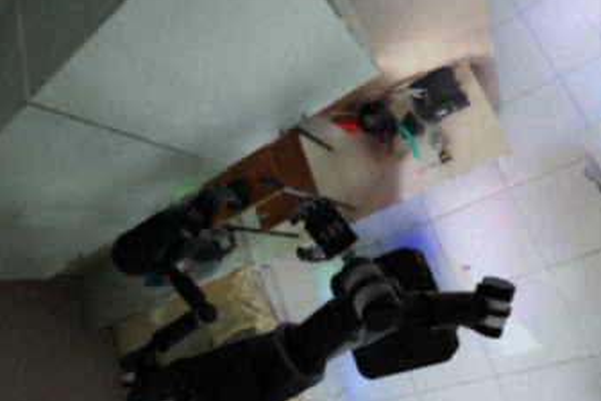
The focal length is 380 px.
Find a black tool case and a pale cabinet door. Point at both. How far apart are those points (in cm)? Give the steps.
Black tool case: at (442, 74), depth ≈ 172.7 cm
Pale cabinet door: at (163, 65), depth ≈ 83.4 cm
Offset in the image plane ≈ 99.3 cm
Depth offset = 172.7 - 83.4 = 89.3 cm
Total distance = √(offset in the image plane² + depth offset²) = √(99.3² + 89.3²) = 133.5 cm
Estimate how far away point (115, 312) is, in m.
2.645
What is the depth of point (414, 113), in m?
1.869
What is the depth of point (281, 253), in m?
2.170
